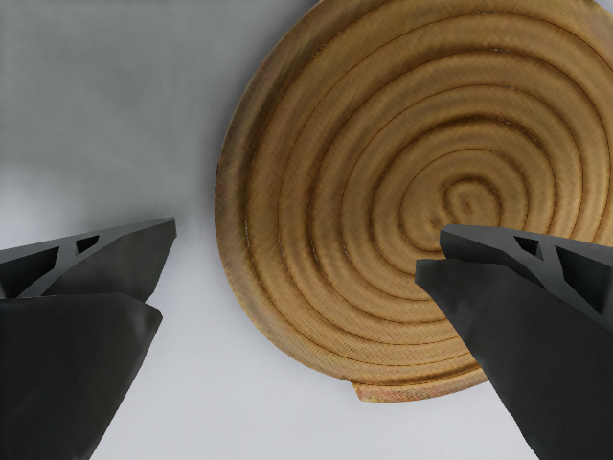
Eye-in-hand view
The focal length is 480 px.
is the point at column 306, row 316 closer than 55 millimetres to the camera no
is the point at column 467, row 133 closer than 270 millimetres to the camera yes
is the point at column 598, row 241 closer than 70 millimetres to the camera no
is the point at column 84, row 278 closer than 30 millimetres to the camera no
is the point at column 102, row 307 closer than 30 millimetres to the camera no
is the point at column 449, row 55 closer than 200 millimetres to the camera yes
